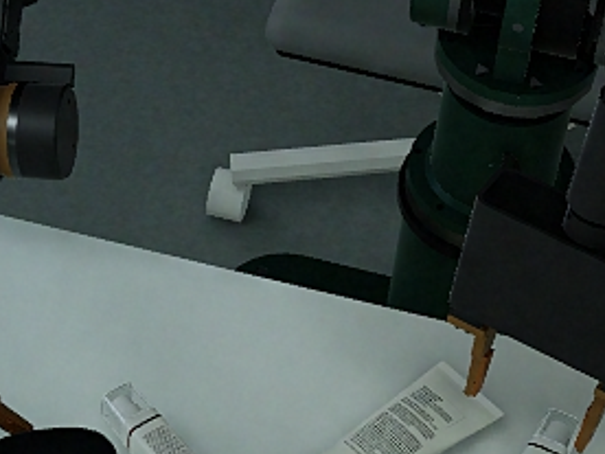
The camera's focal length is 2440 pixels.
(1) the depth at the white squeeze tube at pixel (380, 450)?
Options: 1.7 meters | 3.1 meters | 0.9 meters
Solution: 1.7 meters
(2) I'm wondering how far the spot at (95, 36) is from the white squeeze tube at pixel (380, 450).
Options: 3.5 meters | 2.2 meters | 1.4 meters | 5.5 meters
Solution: 1.4 meters
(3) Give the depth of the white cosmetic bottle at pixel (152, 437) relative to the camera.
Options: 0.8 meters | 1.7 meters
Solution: 1.7 meters
